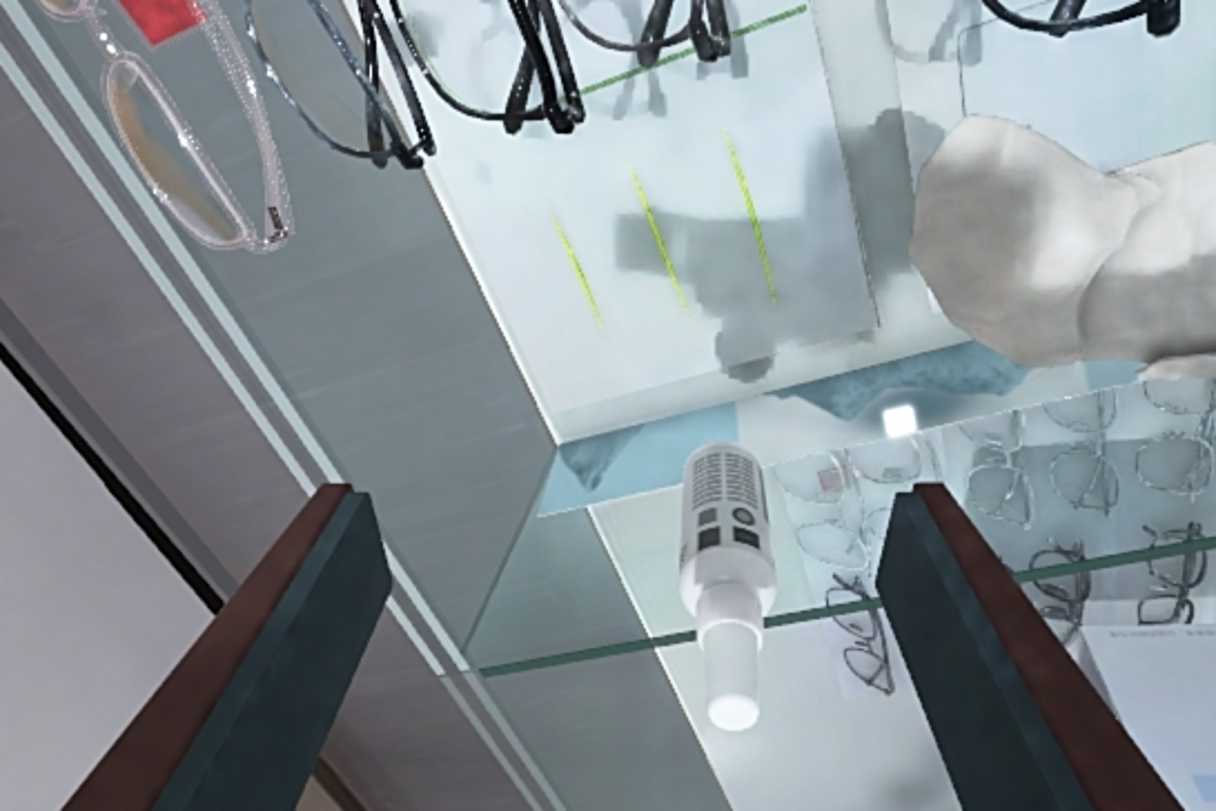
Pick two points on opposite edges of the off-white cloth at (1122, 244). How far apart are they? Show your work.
Actual span: about 6.8 cm
Edge pixels: (1110, 358), (1132, 164)
Apparent span = sqrt((1132 - 1110)^2 + (358 - 164)^2) = 195 px
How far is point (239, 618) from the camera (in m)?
0.078
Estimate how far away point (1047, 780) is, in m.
0.062
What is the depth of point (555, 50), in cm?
19.8
